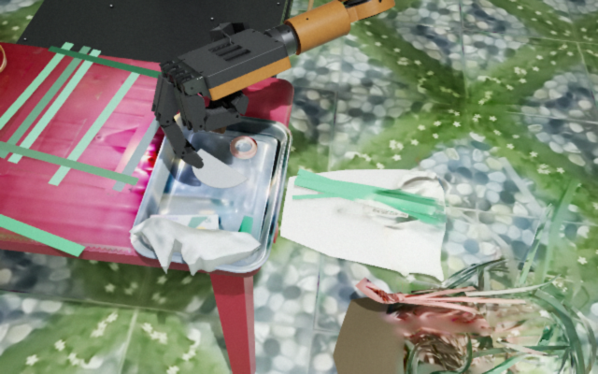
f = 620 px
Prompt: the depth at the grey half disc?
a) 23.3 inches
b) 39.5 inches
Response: b

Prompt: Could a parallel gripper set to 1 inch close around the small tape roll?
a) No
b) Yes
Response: a

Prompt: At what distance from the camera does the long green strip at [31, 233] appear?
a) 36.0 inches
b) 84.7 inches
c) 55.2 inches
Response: a

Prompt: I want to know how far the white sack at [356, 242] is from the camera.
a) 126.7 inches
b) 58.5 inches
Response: b

